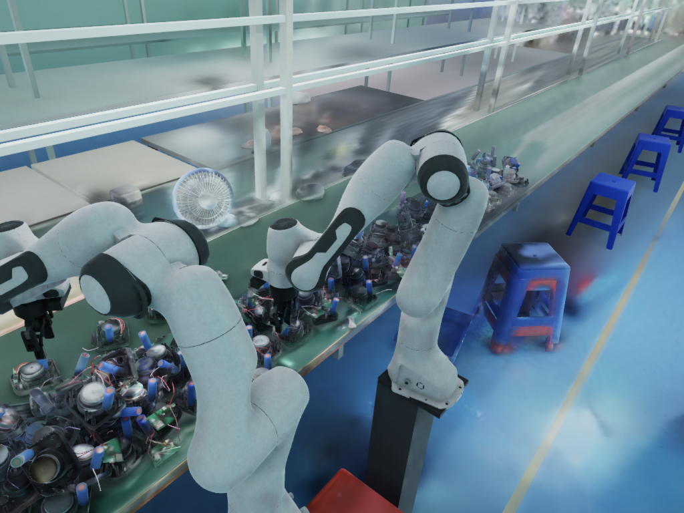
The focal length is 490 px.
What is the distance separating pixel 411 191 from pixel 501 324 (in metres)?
0.845

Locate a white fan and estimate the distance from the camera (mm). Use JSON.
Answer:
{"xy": [213, 194], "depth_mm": 2067}

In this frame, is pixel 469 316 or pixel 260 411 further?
pixel 469 316

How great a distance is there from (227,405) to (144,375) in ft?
1.932

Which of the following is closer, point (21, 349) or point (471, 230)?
point (471, 230)

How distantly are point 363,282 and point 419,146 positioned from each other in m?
0.754

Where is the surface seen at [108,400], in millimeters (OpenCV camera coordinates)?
(-499, 307, 1056)

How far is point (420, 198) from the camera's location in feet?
8.083

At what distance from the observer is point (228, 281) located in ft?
5.959

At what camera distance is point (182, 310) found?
744 millimetres

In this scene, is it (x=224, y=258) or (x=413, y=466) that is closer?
(x=413, y=466)

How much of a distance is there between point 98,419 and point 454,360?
182.9 centimetres

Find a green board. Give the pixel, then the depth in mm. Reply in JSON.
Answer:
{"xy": [156, 452], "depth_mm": 1175}

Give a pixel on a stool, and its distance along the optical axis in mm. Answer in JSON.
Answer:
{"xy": [553, 267], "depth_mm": 2479}

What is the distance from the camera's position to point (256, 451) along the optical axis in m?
0.795

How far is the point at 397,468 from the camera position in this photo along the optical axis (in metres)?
1.563

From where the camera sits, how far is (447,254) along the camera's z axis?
1.161 metres

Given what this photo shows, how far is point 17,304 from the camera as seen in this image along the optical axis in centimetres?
98.8

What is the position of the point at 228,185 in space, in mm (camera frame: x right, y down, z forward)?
(-477, -298, 2069)

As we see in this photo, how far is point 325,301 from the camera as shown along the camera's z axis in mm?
1652
